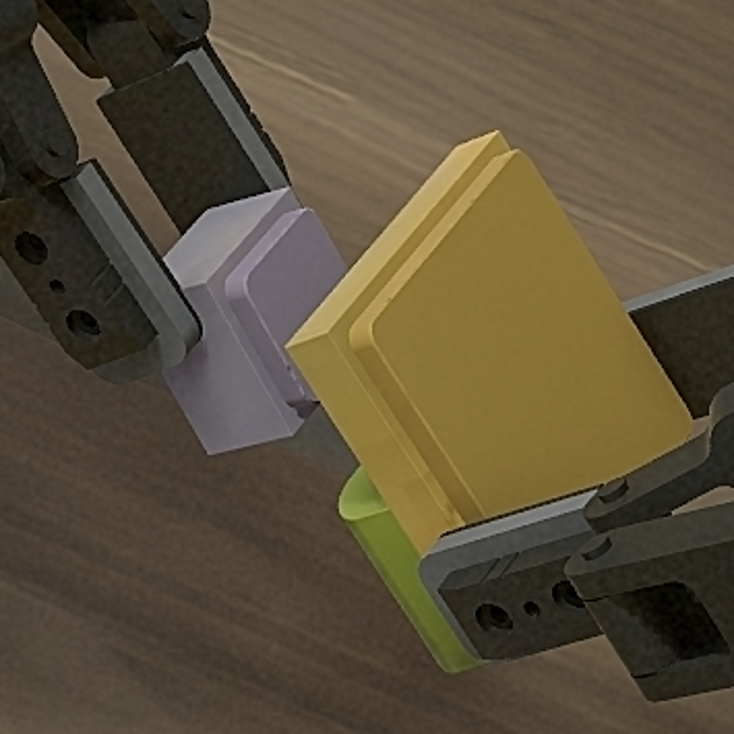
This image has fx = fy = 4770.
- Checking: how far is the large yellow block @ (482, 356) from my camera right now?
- It's roughly 77.2cm from the lens.
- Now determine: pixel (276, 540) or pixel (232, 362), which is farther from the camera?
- That's pixel (276, 540).
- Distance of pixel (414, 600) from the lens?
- That's 77.6cm.
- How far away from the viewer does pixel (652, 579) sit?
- The camera is 70.5cm from pixel (652, 579).
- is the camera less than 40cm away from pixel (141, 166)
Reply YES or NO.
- NO
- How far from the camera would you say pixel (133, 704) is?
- 89.8cm or so.
